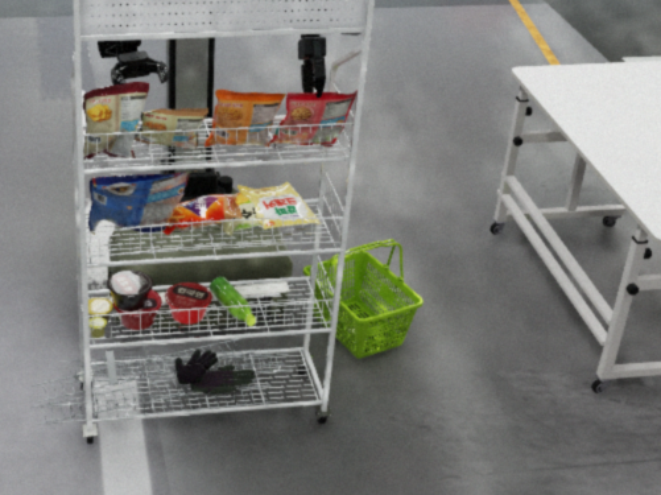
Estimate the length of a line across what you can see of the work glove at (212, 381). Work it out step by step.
Actual size ≈ 20.4 cm
Edges: (190, 386), (254, 373)
Size in the image = √((254 - 190)² + (386 - 373)²) = 65 px
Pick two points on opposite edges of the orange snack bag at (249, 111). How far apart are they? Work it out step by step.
Actual size ≈ 15.2 cm
Edges: (215, 109), (276, 113)
Size in the image = √((276 - 215)² + (113 - 109)²) = 61 px
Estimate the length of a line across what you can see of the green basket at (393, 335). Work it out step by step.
Actual size ≈ 36.2 cm
Edges: (356, 247), (389, 349)
Size in the image = √((389 - 356)² + (349 - 247)²) = 107 px
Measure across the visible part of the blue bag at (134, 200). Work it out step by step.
Actual size ≈ 23.1 cm
Edges: (91, 203), (180, 198)
Size in the image = √((180 - 91)² + (203 - 198)²) = 89 px
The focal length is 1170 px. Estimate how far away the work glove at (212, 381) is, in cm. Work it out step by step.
Distance from the camera = focal length · actual size / size in the image = 1170 · 20.4 / 65 = 367.2 cm
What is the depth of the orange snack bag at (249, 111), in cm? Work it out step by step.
Distance from the camera = focal length · actual size / size in the image = 1170 · 15.2 / 61 = 291.5 cm
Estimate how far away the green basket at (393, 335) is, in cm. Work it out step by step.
Distance from the camera = focal length · actual size / size in the image = 1170 · 36.2 / 107 = 395.8 cm
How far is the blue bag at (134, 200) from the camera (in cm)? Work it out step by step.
Distance from the camera = focal length · actual size / size in the image = 1170 · 23.1 / 89 = 303.7 cm
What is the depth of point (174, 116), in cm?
282.0
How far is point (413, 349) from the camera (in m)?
3.783
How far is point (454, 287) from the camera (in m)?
4.093
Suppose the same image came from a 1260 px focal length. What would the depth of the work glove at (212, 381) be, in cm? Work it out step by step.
Distance from the camera = focal length · actual size / size in the image = 1260 · 20.4 / 65 = 395.4 cm
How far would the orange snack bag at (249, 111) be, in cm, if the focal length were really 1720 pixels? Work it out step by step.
Distance from the camera = focal length · actual size / size in the image = 1720 · 15.2 / 61 = 428.6 cm
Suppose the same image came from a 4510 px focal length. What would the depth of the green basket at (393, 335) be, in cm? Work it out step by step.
Distance from the camera = focal length · actual size / size in the image = 4510 · 36.2 / 107 = 1525.8 cm
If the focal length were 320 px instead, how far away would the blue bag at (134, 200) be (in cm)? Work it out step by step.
Distance from the camera = focal length · actual size / size in the image = 320 · 23.1 / 89 = 83.1 cm
